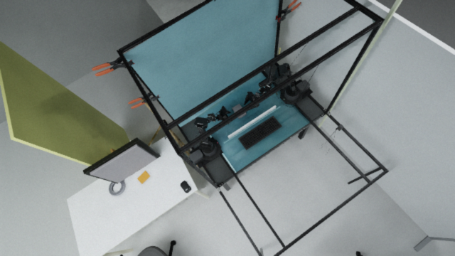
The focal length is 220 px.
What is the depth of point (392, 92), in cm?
158.1
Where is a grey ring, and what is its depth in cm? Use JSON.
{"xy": [121, 191], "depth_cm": 197.6}
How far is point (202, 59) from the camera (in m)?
1.68
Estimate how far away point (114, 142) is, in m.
2.46
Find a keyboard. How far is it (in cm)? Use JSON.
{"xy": [254, 134], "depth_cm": 202.4}
